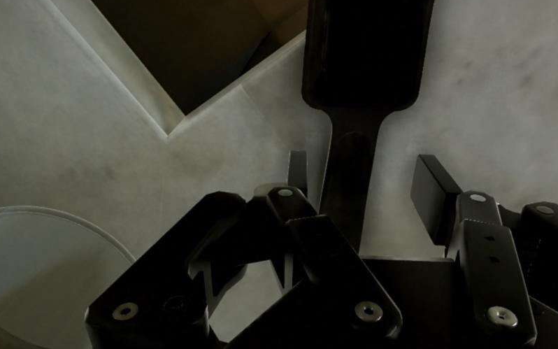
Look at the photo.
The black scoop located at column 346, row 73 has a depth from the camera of 16.7 cm.
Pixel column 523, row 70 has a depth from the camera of 16.5 cm.
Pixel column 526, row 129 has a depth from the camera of 17.5 cm.
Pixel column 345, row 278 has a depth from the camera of 8.1 cm.
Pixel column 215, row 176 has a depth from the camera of 19.3 cm.
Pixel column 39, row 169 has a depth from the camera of 19.6 cm.
